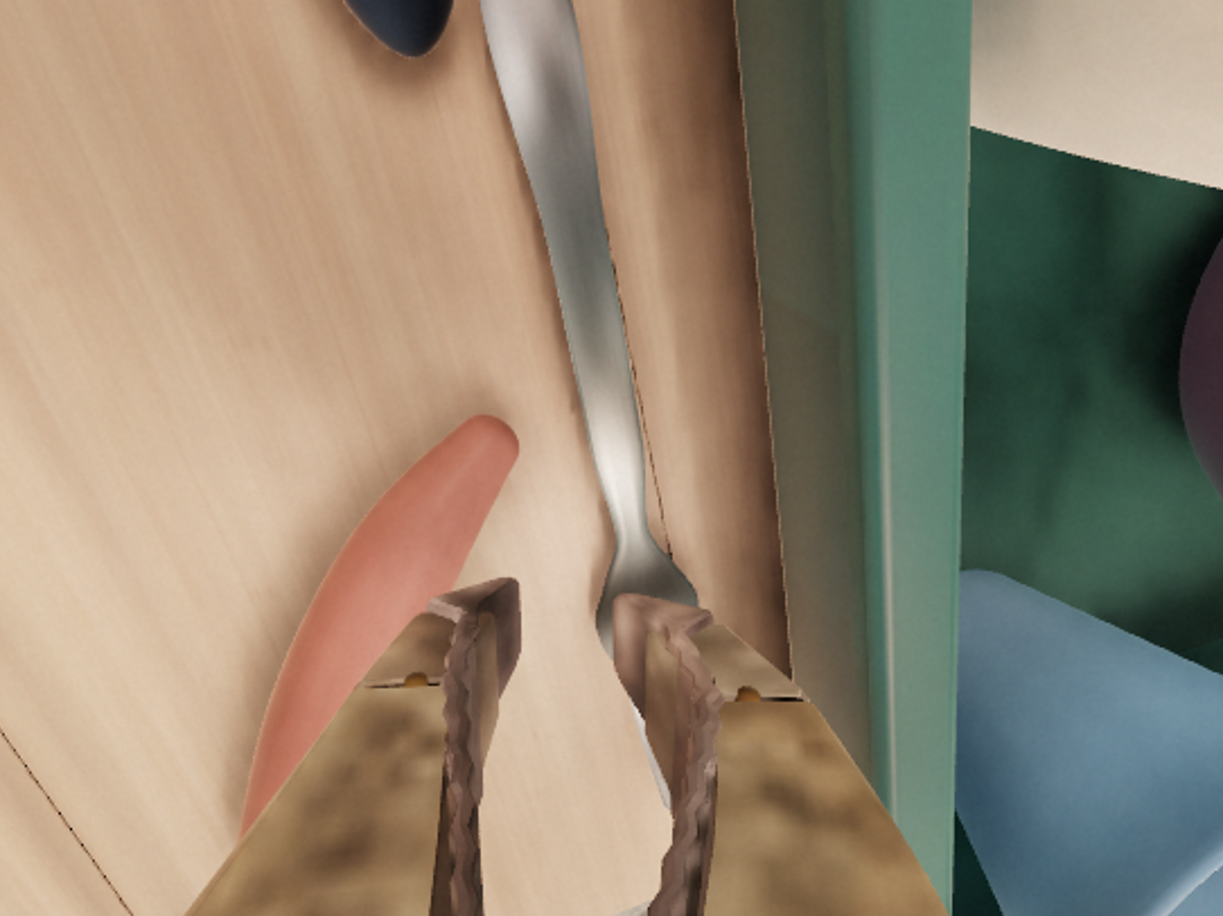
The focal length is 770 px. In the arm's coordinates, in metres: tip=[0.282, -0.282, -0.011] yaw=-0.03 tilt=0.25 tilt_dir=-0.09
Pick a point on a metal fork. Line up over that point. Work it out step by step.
Metal fork: pixel (524, 59)
Spot straight below the gripper: (542, 510)
Offset right in the image ≈ -0.001 m
Offset up in the image ≈ 0.096 m
Image right, in the arm's axes = (cos(yaw), sin(yaw)) = (cos(-0.03), sin(-0.03)) = (1.000, -0.030)
Image up, in the arm's axes = (-sin(yaw), cos(yaw)) = (0.030, 1.000)
Move = offset right · image right + offset up · image up = -0.001 · (1.000, -0.030) + 0.096 · (0.030, 1.000) = (0.002, 0.096) m
Goal = tip + move = (0.282, -0.282) + (0.002, 0.096) = (0.284, -0.186) m
Distance to move = √(0.002² + 0.096²) = 0.096 m
Lined up before moving (within 0.02 m)? 0.096 ≥ 0.02, so no
